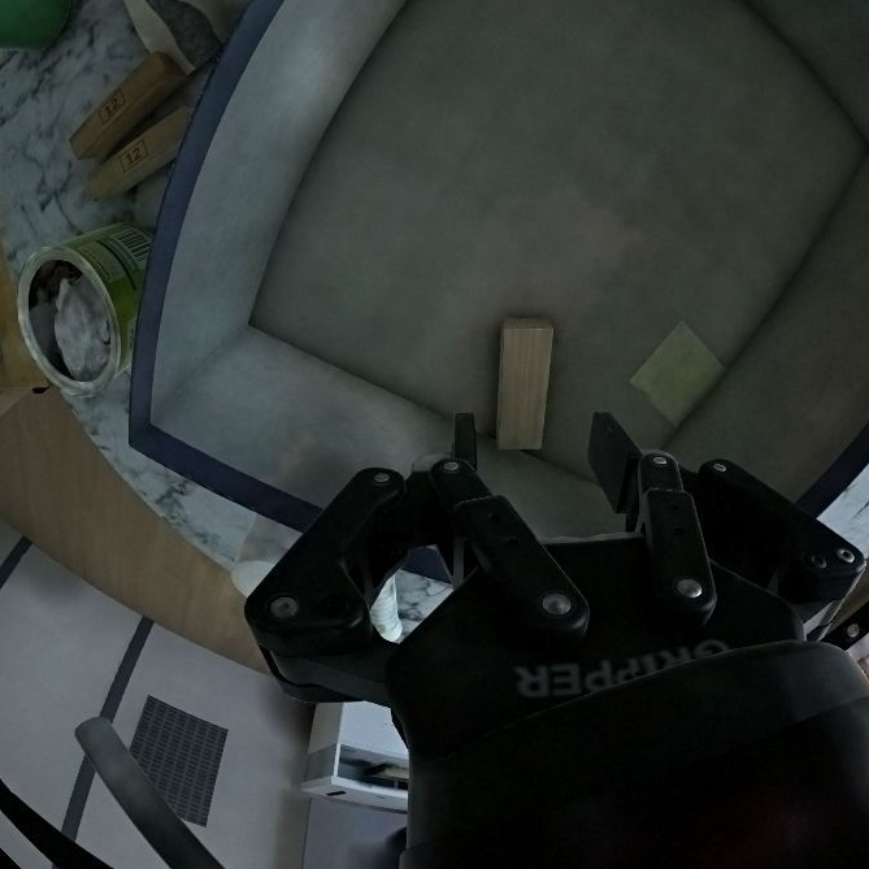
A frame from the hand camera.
<question>Does a 1 centimeter opening suffice to grasp the wooden block at [528, 396] across its width? Reply YES or NO.</question>
<answer>NO</answer>
<question>distance from camera to the wooden block at [528, 396] (cm)?</question>
<answer>Approx. 23.9 centimeters</answer>
